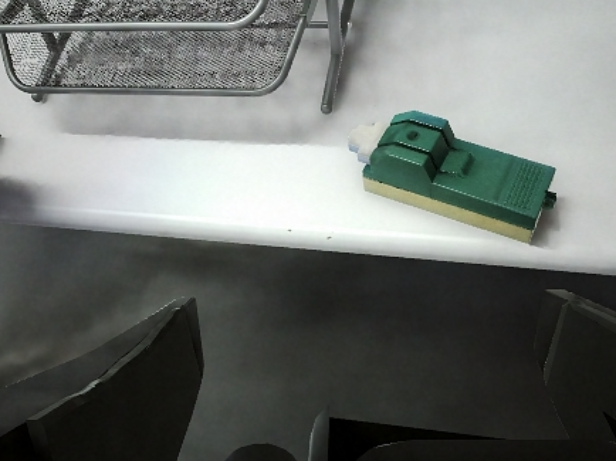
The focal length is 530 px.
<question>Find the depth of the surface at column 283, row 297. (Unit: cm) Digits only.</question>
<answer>119.4</answer>
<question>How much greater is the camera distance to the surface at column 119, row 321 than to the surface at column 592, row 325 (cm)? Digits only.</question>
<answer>114.1</answer>
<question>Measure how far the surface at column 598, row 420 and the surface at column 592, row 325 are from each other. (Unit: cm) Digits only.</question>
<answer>1.8</answer>
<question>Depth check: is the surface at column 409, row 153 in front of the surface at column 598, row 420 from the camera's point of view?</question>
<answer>no</answer>
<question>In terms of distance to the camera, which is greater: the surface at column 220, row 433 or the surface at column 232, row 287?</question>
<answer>surface at column 232, row 287</answer>
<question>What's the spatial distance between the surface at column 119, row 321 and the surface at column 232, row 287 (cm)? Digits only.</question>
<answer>27.1</answer>
